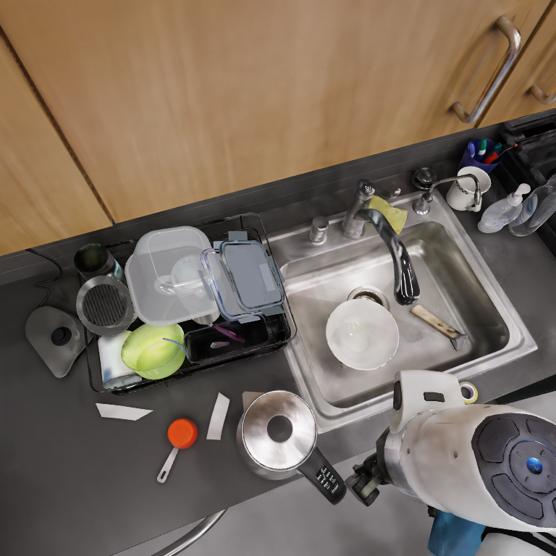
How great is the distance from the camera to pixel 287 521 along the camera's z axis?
150.7 centimetres

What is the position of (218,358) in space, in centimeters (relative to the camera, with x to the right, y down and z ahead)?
(-11.5, 15.5, 78.4)

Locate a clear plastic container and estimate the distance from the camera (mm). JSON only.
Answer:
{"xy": [164, 276], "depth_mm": 694}

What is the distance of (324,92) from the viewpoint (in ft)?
1.248

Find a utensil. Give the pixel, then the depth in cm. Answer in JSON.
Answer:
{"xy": [455, 334], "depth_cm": 105.5}

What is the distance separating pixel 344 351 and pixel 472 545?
0.624 metres

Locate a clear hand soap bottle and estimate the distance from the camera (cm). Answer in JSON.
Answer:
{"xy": [502, 213], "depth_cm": 97.6}

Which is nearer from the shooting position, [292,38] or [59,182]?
[292,38]

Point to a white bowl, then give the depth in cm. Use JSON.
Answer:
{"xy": [371, 333], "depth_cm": 104.1}

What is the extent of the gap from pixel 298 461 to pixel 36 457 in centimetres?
53.9

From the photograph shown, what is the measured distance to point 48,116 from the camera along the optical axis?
1.000 feet

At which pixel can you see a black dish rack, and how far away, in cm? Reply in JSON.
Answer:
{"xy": [277, 339], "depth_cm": 89.4}

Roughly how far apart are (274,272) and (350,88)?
0.509m

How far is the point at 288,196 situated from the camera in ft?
3.415

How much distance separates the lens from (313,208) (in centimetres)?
107.1

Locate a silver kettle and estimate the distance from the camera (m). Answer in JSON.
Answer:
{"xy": [286, 445], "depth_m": 0.609}

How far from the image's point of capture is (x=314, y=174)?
3.269ft

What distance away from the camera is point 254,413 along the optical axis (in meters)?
0.629

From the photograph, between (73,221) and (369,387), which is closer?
(73,221)

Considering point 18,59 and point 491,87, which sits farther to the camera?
point 491,87

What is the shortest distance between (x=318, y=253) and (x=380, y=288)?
0.764ft

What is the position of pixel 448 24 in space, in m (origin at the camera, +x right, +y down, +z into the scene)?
(0.152, -0.225, 0.363)

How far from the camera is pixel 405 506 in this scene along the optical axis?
1.543 meters
